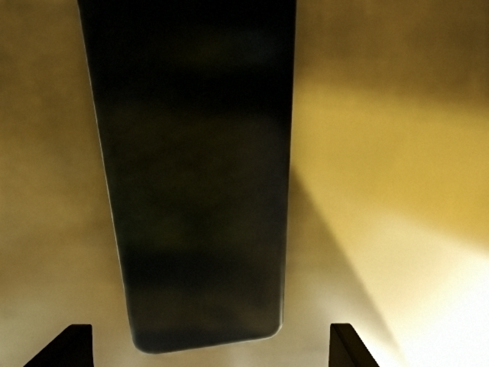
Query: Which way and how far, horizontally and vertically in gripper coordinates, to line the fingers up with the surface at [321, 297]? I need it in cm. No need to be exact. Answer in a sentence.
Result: The in-plane displacement from the gripper axis to the surface at [321, 297] amounts to 6 cm right and 1 cm down.
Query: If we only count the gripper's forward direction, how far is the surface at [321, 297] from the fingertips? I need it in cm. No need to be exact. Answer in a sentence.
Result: The forward distance from the fingertips along the tool axis to the surface at [321, 297] is 2 cm.
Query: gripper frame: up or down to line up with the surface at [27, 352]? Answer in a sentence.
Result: In the gripper's own frame, pointing straight at the surface at [27, 352] requires the gripper to move down.
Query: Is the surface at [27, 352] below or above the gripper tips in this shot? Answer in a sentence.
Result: In the shot, the surface at [27, 352] is below the gripper tips.
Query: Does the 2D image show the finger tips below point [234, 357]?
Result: No.
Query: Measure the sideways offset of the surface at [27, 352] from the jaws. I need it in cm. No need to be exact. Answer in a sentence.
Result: Seen from the wrist camera, the surface at [27, 352] is offset from the fingertips by 10 cm left.
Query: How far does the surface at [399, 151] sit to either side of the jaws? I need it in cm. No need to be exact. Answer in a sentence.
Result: Lining my fingers up with the surface at [399, 151] takes a sideways move of 9 cm right.
